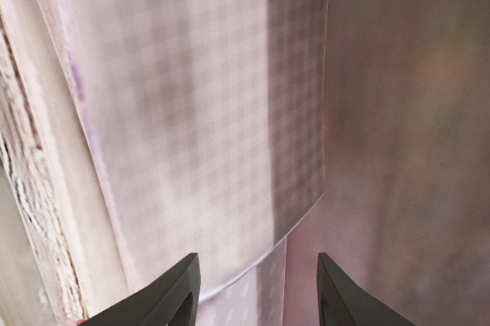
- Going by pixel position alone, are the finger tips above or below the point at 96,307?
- above
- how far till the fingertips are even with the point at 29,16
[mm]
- 79mm
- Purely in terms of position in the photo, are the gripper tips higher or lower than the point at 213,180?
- lower
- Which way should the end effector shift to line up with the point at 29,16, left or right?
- left
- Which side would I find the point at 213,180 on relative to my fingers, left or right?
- left
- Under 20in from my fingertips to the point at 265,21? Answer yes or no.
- yes
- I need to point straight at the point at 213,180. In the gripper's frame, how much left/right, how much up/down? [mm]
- 40mm to the left, 37mm down
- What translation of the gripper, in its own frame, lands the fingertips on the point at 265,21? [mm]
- 2mm to the left, 65mm up, 207mm forward
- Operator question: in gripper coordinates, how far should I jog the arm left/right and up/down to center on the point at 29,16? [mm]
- 106mm to the left, 80mm up
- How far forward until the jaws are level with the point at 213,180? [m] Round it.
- 0.14m
